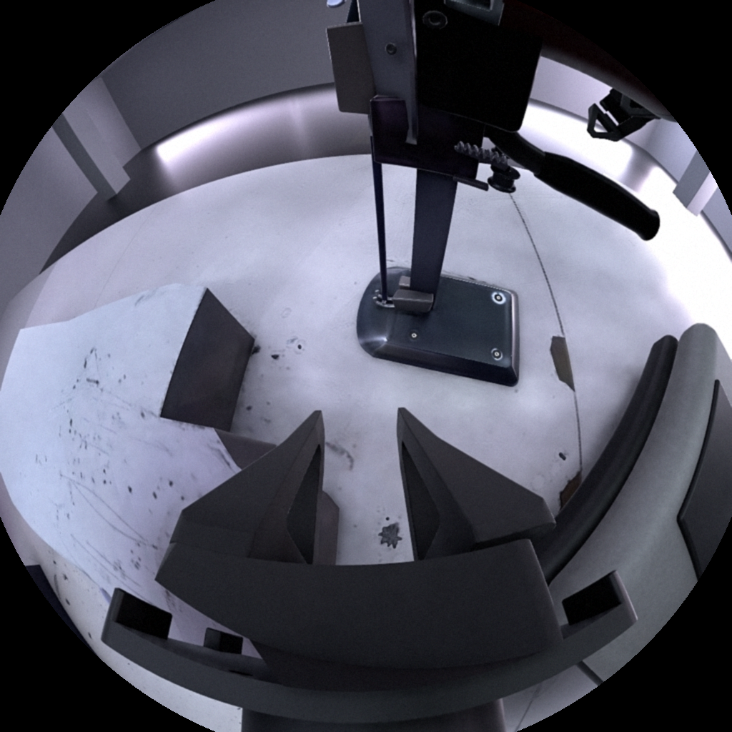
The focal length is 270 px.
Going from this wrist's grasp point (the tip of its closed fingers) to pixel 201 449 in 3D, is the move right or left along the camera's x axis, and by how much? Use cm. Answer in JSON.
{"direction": "left", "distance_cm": 14.9}

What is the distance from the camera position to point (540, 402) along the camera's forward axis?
13.36 inches

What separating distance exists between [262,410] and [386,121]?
0.371 m

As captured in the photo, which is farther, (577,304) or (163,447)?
(577,304)

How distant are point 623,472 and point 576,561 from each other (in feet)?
0.409

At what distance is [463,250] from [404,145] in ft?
1.107

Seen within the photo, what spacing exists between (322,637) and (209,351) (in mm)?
345

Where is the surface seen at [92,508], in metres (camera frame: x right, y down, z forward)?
(-0.352, 0.183, 0.187)

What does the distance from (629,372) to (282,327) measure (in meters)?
0.631

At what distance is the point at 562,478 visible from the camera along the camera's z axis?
0.294m

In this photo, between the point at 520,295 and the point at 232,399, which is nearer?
the point at 232,399

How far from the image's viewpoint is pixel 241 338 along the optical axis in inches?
14.93

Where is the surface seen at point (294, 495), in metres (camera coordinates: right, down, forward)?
(-0.019, 0.034, 0.065)

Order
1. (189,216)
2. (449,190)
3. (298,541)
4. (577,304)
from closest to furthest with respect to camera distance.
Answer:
1. (298,541)
2. (449,190)
3. (577,304)
4. (189,216)

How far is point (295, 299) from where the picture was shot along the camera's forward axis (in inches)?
17.32

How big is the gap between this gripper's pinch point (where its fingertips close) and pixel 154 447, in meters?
0.245

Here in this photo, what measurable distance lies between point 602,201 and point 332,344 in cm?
37.6

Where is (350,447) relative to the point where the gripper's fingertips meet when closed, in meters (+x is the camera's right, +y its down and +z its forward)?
(-0.017, 0.082, 0.226)

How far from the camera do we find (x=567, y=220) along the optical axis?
19.13 inches

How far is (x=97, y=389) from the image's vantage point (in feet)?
0.817

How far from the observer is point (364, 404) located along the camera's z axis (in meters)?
0.363

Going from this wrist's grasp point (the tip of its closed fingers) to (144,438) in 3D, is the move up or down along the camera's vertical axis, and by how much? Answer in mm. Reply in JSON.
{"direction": "down", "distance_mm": 55}

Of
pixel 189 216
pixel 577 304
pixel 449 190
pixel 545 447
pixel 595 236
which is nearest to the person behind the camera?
pixel 449 190

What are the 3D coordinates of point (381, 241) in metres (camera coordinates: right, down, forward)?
(0.017, -0.139, 0.282)

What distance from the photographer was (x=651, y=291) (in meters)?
0.395

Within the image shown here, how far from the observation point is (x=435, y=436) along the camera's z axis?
0.266 ft

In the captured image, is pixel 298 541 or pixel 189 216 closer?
pixel 298 541
